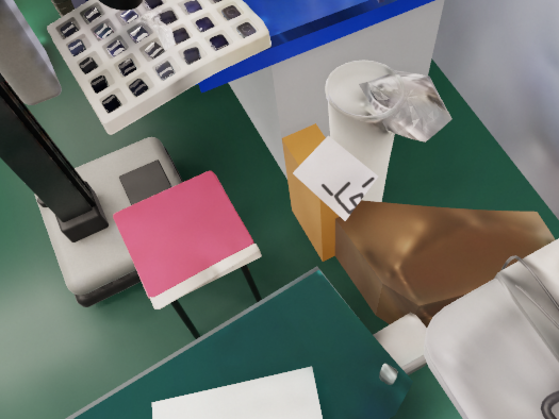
Between the white tray located at <243, 46> and the white sign sheet located at <347, 174>, the lens is nearest to the white tray.
The pink stool located at <186, 253> has a depth from the camera of 144 centimetres.
Taking depth into account, the white sign sheet located at <347, 174> and the clear plastic bag located at <423, 110> are 29 centimetres apart.
Seen from the camera, the crumpled translucent strip located at <160, 28> lies at a depth of 136 centimetres.
The clear plastic bag located at <423, 110> lies at roughly 144 centimetres from the camera.
The crumpled translucent strip located at <160, 28> and the white tray located at <243, 46> sit about 23 centimetres from each other.
The point at <50, 232> has a depth from the camera of 182 centimetres.
Straight-line distance, the pink stool located at <186, 253> to the point at <50, 232>: 64 centimetres.
